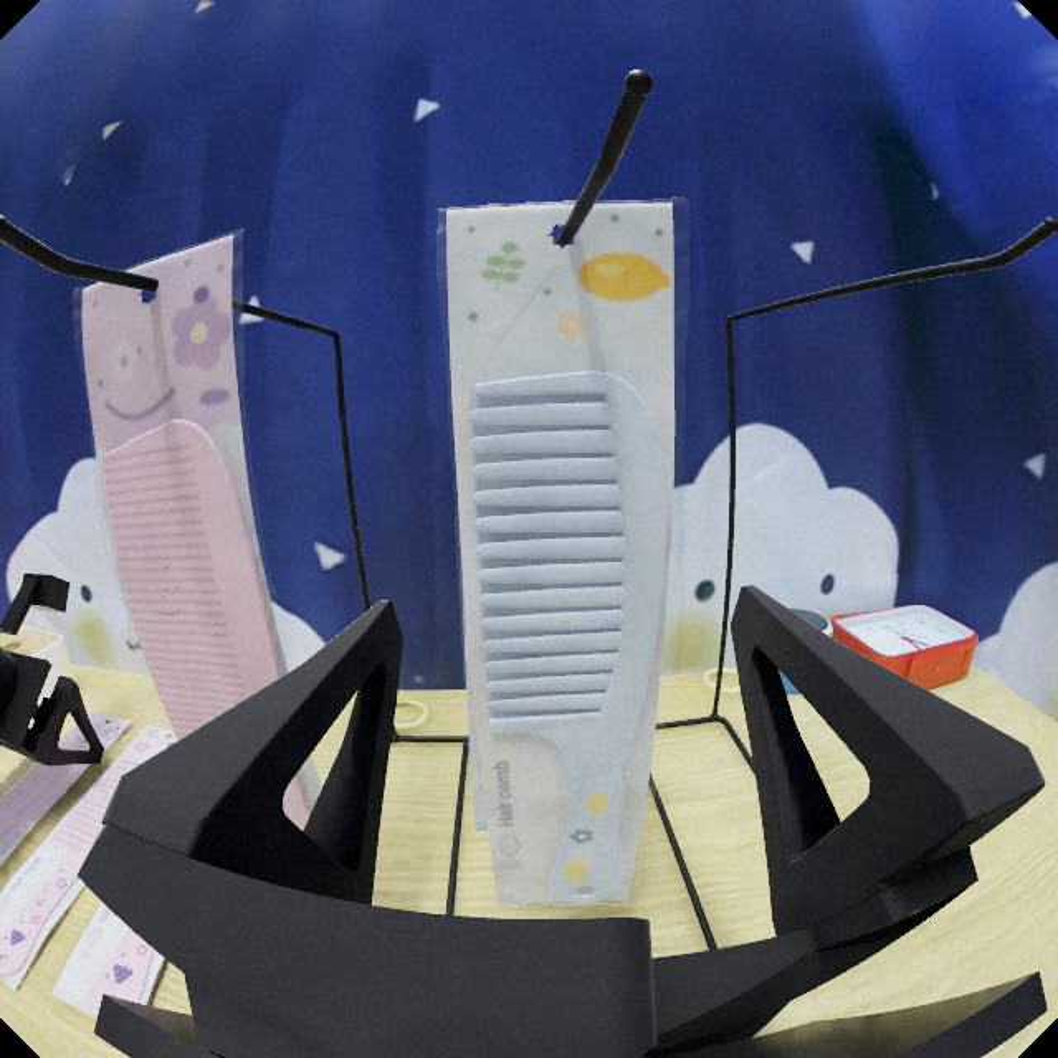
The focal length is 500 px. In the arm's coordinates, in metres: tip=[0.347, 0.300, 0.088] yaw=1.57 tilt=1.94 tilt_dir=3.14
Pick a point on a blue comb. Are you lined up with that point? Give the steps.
Blue comb: at (595, 633)
Where the gripper would land if lowered straight down: (562, 971)
Offset right in the image ~ 0.009 m
Offset up in the image ~ 0.020 m
Image right, in the arm's axes = (cos(yaw), sin(yaw)) = (cos(1.57), sin(1.57)) = (0.001, 1.000)
Image up, in the arm's axes = (-sin(yaw), cos(yaw)) = (-1.000, 0.001)
Move = offset right * image right + offset up * image up = 0.009 * (0.001, 1.000) + 0.020 * (-1.000, 0.001) = (-0.020, 0.009) m
Target = tip + move = (0.347, 0.300) + (-0.020, 0.009) = (0.327, 0.309) m
Distance to move = sqrt((-0.020)**2 + 0.009**2) = 0.022 m
Lined up (within 0.02 m)? 0.022 >= 0.02, so no
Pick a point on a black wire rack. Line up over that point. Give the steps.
Black wire rack: at (906, 278)
Where the gripper would land if lowered straight down: (562, 971)
Offset right in the image ~ 0.119 m
Offset up in the image ~ 0.031 m
Image right, in the arm's axes = (cos(yaw), sin(yaw)) = (cos(1.57), sin(1.57)) = (0.001, 1.000)
Image up, in the arm's axes = (-sin(yaw), cos(yaw)) = (-1.000, 0.001)
Move = offset right * image right + offset up * image up = 0.119 * (0.001, 1.000) + 0.031 * (-1.000, 0.001) = (-0.031, 0.119) m
Target = tip + move = (0.347, 0.300) + (-0.031, 0.119) = (0.316, 0.419) m
Distance to move = sqrt((-0.031)**2 + 0.119**2) = 0.123 m
Lined up before the move (within 0.02 m)? 0.123 >= 0.02, so no
